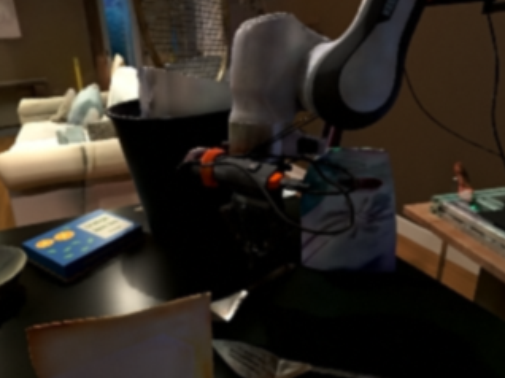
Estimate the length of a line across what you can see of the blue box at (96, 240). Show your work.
Actual size ≈ 20.7 cm
Endpoints: (37, 266), (137, 222)
Size in pixels = √((137 - 37)² + (266 - 222)²) = 109 px
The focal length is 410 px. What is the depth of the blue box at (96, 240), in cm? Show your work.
Depth = focal length · actual size / size in pixels = 410 · 20.7 / 109 = 77.9 cm
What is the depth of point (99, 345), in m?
0.331
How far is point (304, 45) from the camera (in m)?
0.524
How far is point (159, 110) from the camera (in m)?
0.676
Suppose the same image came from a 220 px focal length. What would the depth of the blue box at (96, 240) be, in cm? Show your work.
Depth = focal length · actual size / size in pixels = 220 · 20.7 / 109 = 41.8 cm
